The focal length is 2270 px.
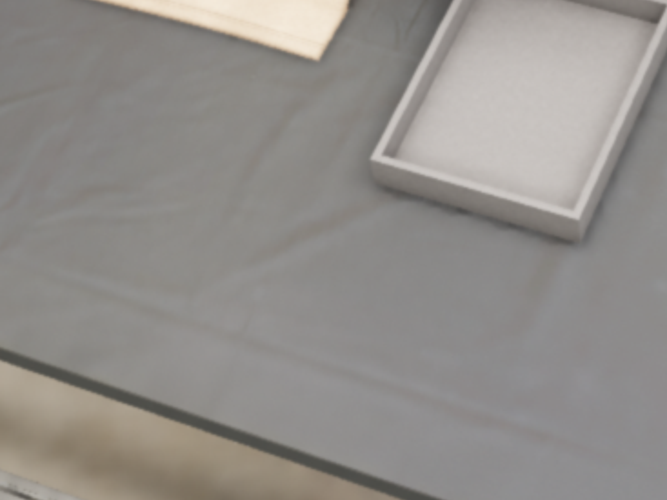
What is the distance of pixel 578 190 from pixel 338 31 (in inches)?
12.62

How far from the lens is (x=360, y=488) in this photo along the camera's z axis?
10.065 ft

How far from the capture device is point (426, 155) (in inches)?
87.13

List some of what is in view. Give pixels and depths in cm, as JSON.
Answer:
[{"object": "box", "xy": [533, 110], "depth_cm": 222.8}]

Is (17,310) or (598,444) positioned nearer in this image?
(598,444)

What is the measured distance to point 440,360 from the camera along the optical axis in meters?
2.086

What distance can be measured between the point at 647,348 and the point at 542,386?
0.103 meters

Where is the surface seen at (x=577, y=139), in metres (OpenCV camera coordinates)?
(0.237, -0.108, 2.202)

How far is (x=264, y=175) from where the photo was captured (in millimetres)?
2229

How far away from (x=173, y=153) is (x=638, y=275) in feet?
1.579

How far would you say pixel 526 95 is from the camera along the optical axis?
2.239 metres

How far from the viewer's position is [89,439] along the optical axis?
124.52 inches

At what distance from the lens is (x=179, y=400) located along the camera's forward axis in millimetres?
2097

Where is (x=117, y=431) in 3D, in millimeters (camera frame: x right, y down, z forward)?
(-299, 251, 3164)

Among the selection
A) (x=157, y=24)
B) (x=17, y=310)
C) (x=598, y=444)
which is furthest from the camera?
(x=157, y=24)

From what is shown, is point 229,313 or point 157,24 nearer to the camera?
point 229,313

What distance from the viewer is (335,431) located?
81.03 inches

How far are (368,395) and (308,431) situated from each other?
0.064 m
